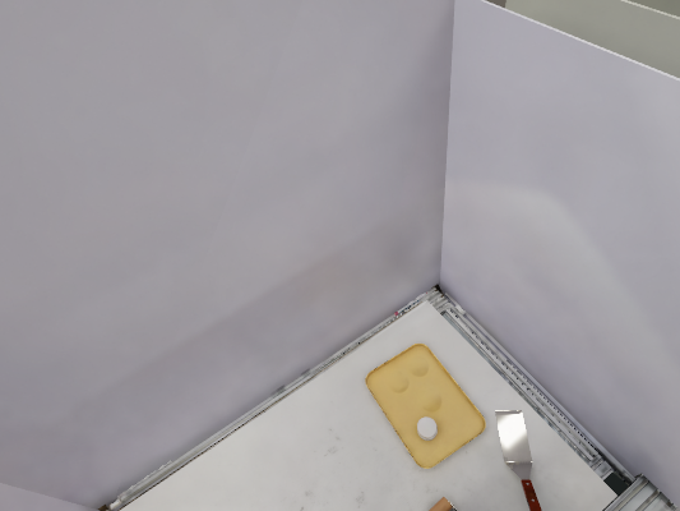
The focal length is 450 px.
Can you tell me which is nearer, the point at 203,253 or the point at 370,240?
the point at 203,253

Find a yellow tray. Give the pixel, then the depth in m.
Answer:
[411,376], 1.331 m

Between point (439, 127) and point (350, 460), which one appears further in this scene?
point (350, 460)

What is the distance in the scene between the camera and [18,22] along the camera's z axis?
0.507 metres

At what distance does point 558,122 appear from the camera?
759 millimetres

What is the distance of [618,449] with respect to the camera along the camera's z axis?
1.129 metres

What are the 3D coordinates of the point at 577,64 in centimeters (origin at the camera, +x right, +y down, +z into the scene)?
(36.0, -28.9, 67.3)

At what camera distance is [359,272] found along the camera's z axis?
121.3 centimetres

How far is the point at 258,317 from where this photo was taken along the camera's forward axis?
1.093 metres

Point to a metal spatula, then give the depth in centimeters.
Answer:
(516, 446), 117.5 centimeters

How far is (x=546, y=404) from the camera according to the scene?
4.084ft

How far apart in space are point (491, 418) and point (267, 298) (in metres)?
0.704

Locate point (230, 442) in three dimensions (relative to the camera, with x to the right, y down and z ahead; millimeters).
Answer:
(-315, 537, 1295)

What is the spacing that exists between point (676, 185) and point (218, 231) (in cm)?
75.0

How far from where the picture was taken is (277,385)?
1358mm

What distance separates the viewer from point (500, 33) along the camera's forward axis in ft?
2.511

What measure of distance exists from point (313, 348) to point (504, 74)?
2.906ft

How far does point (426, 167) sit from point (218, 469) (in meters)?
0.990

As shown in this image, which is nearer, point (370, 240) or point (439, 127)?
point (439, 127)
